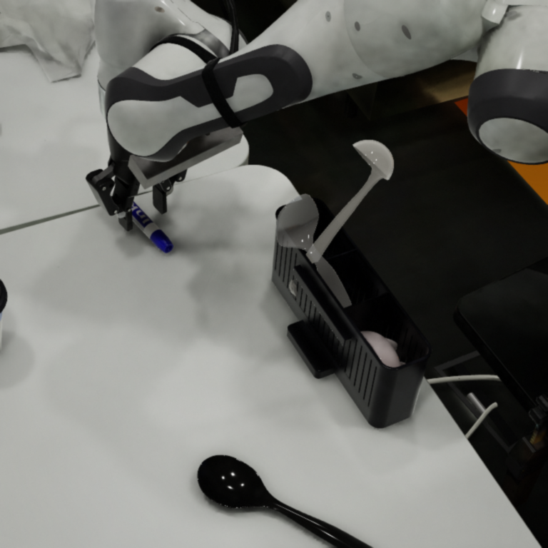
The actual distance between the translucent spoon at (385, 160) and the translucent utensil at (300, 216) is close to 0.1 m.
The blue white marker at (148, 227) is more remote from the camera than the black spoon at (237, 485) by 0.2 m.
A string stretched from the blue white marker at (148, 227) to the surface at (350, 501) would measure 0.4 m.
From where the picture was taken, the surface at (203, 500) is about 1.4 m away.
Relative to the camera, the surface at (463, 540) sits at a depth of 1.4 m.
